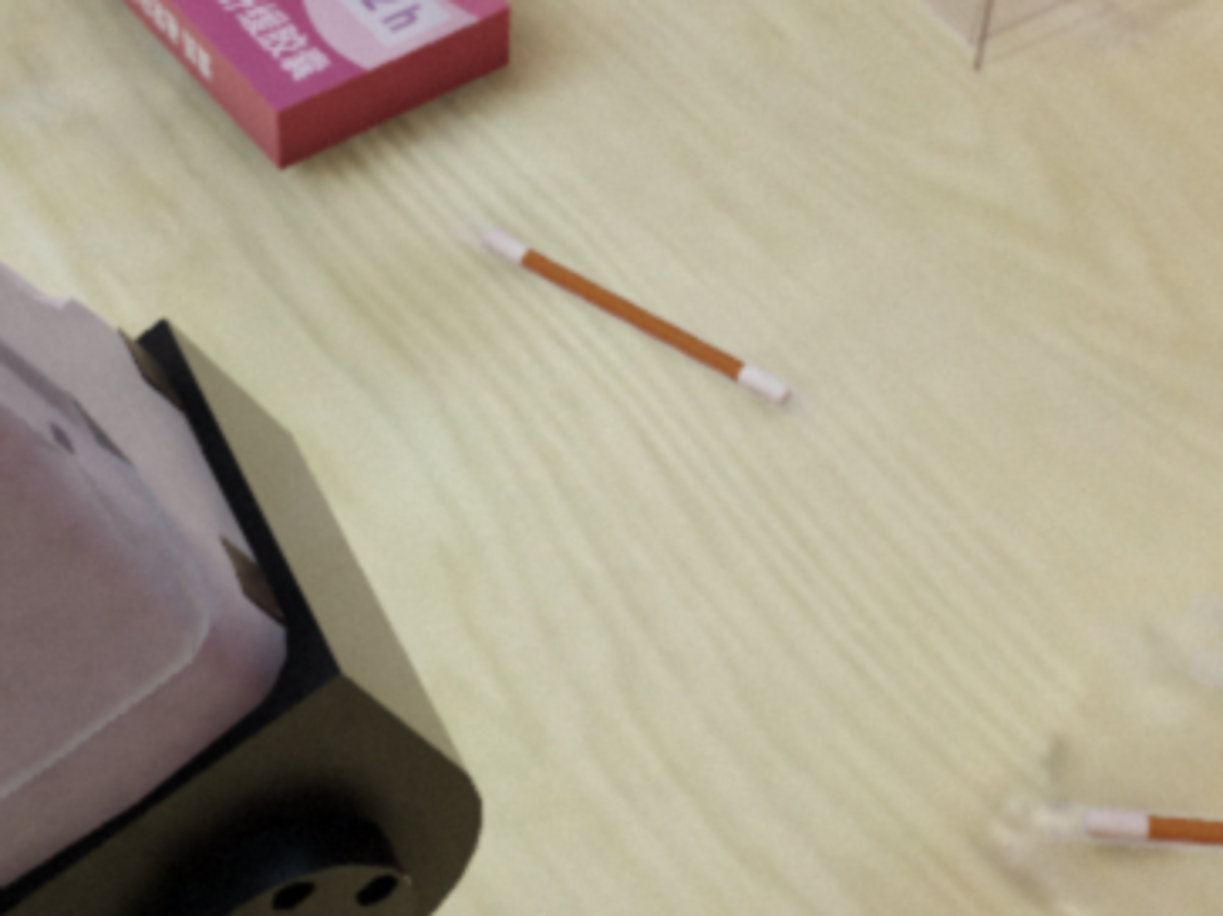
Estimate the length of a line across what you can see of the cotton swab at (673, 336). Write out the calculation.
Actual span: about 9.7 cm
Opposite edges: (458, 222), (811, 410)
Apparent span = sqrt((811 - 458)^2 + (410 - 222)^2) = 400 px
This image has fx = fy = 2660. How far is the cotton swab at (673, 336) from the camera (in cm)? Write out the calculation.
Depth = focal length * actual span / apparent span = 2660 * 9.7 / 400 = 64.5 cm
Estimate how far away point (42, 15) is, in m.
0.682
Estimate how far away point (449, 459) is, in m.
0.580
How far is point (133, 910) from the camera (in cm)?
34.5
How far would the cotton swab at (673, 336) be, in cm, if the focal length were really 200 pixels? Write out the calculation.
Depth = focal length * actual span / apparent span = 200 * 9.7 / 400 = 4.8 cm
